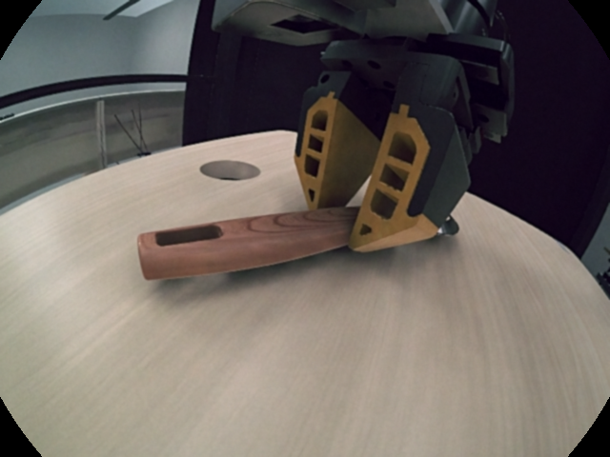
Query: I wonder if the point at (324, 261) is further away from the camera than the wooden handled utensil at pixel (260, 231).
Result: Yep.
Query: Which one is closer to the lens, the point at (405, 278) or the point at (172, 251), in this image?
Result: The point at (172, 251) is the nearer one.
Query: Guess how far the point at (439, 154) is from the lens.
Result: Maybe 6.7 centimeters.
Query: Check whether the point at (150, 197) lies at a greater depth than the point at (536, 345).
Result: Yep.
